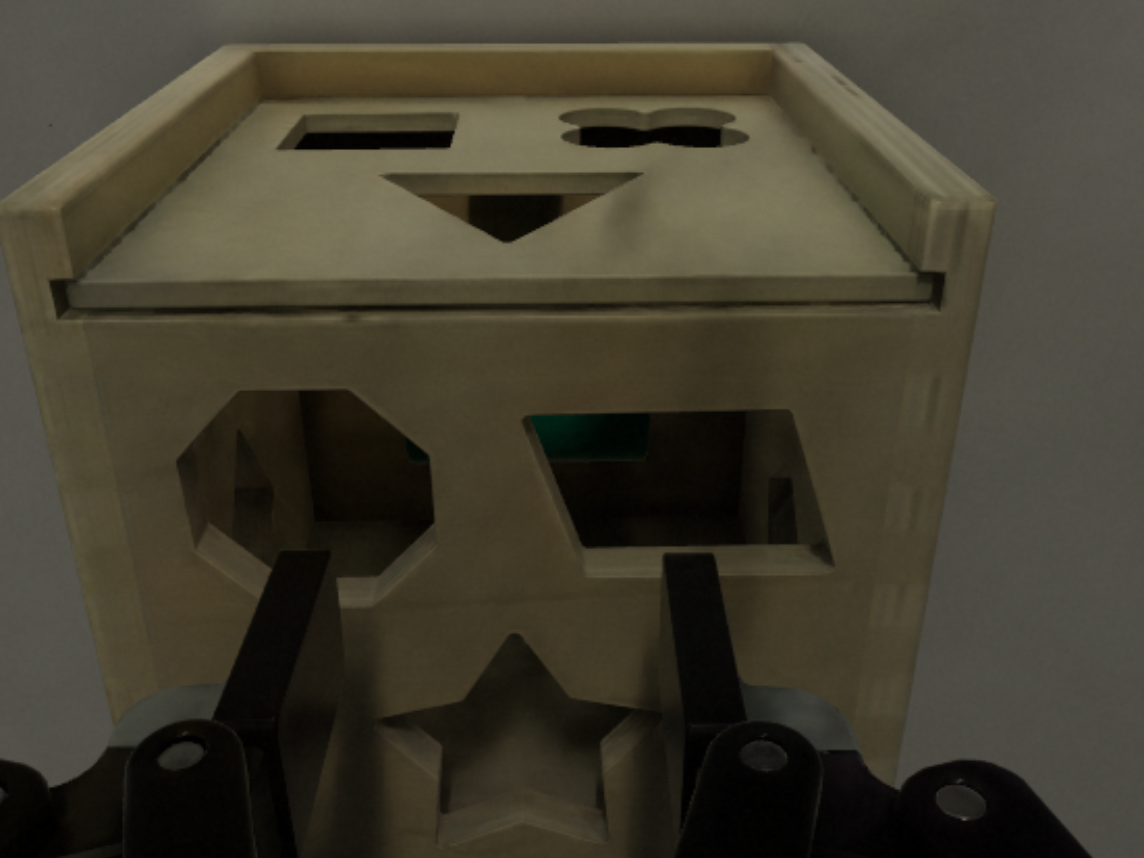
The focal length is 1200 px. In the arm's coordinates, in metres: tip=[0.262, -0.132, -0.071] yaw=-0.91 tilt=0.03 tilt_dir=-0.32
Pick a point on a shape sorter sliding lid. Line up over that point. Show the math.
Shape sorter sliding lid: at (393, 242)
Going straight down, the gripper lands at: (503, 512)
Error right in the image ~ -0.017 m
Error up in the image ~ 0.038 m
Image right, in the arm's axes = (cos(yaw), sin(yaw)) = (cos(-0.91), sin(-0.91)) = (0.614, -0.790)
Image up, in the arm's axes = (-sin(yaw), cos(yaw)) = (0.790, 0.614)
Move = error right * image right + error up * image up = -0.017 * (0.614, -0.790) + 0.038 * (0.790, 0.614) = (0.020, 0.037) m
New position = tip + move = (0.262, -0.132) + (0.020, 0.037) = (0.282, -0.095) m
Distance to move = sqrt(0.020**2 + 0.037**2) = 0.042 m
Lined up to begin with (within 0.02 m)? 0.042 >= 0.02, so no
